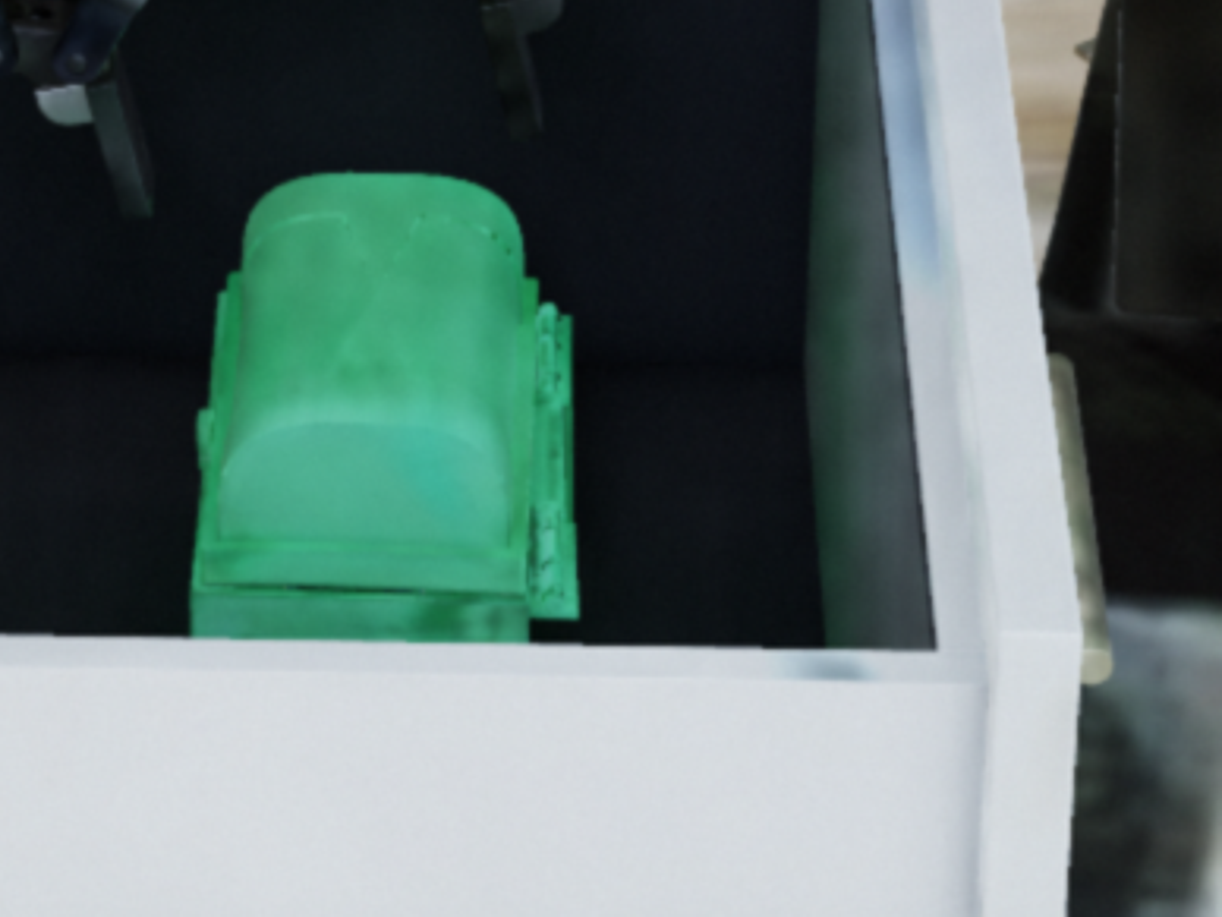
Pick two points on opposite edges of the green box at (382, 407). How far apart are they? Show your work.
Physical size: about 8.9 cm
Opposite edges: (208, 404), (572, 411)
Size in the image = sqrt((572 - 208)^2 + (411 - 404)^2) = 364 px
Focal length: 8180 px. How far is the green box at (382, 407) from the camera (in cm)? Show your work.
Depth = focal length * physical size / size in the image = 8180 * 8.9 / 364 = 200.0 cm
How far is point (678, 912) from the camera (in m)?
1.604
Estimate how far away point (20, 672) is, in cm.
158.5
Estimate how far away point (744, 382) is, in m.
2.078
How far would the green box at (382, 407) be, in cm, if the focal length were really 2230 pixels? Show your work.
Depth = focal length * physical size / size in the image = 2230 * 8.9 / 364 = 54.5 cm
